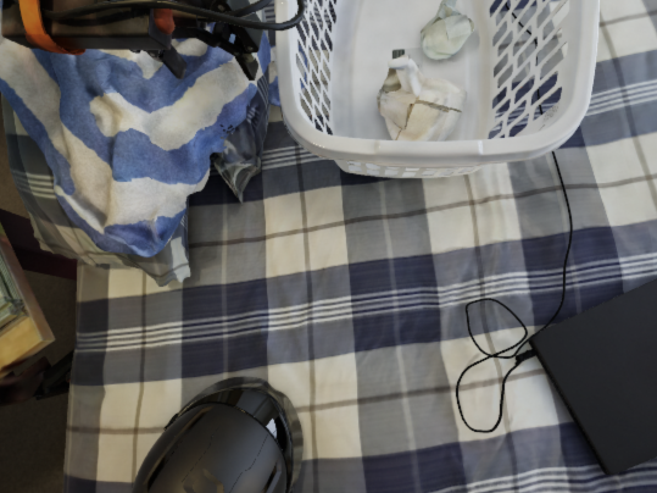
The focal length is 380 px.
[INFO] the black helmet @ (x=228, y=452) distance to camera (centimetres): 53.2
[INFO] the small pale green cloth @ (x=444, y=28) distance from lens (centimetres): 71.3
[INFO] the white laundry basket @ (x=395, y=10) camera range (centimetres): 80.2
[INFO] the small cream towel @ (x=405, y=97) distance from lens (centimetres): 67.8
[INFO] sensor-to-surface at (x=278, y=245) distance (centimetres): 73.5
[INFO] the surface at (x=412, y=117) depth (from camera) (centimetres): 68.2
